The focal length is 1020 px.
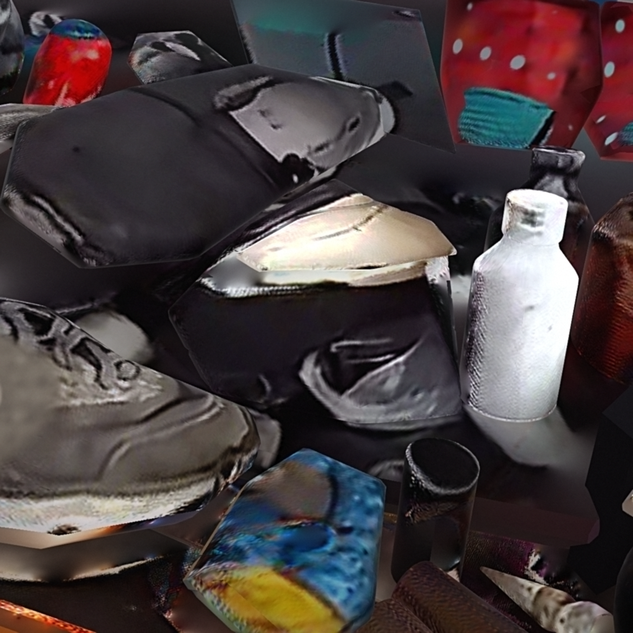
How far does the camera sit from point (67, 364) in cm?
42.3

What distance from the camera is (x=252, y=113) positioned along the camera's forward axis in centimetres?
55.5

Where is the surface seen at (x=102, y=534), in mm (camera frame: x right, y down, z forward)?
(-87, 89, 415)

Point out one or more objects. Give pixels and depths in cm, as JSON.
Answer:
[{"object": "white bottle", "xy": [514, 364], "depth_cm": 45.6}, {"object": "off-white knobbly rod", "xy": [551, 604], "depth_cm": 39.9}]

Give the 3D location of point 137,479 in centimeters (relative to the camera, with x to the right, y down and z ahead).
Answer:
(-7.1, 6.5, 40.5)

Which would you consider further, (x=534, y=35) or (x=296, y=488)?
(x=534, y=35)

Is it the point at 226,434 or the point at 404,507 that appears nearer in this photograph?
the point at 404,507

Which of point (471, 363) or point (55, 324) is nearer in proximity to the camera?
point (55, 324)

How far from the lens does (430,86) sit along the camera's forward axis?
23.70 inches

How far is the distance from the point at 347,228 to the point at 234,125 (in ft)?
0.33

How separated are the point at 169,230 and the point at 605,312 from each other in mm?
215

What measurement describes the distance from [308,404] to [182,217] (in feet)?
0.33

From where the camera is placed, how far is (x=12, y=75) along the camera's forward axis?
772mm

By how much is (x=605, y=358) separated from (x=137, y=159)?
249 mm

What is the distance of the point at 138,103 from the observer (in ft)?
1.81

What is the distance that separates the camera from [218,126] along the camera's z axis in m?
0.54

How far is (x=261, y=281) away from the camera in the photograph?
0.48 meters

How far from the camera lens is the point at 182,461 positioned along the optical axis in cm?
41.6
